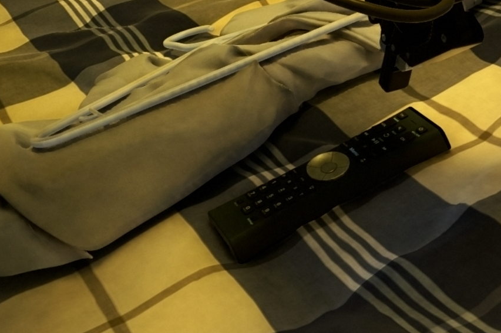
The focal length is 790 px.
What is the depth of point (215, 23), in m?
0.891
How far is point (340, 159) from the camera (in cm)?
60.6
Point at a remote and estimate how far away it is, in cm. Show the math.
Location: (370, 155)
Endpoints: (222, 239), (439, 126)
Size in the image = √((439 − 222)² + (239 − 126)²) = 245 px
True size ≈ 18.7 cm
Depth = focal length × true size / size in the image = 790 × 18.7 / 245 = 60.3 cm
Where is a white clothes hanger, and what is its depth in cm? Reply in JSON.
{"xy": [151, 101], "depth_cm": 61.9}
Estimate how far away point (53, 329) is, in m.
0.516
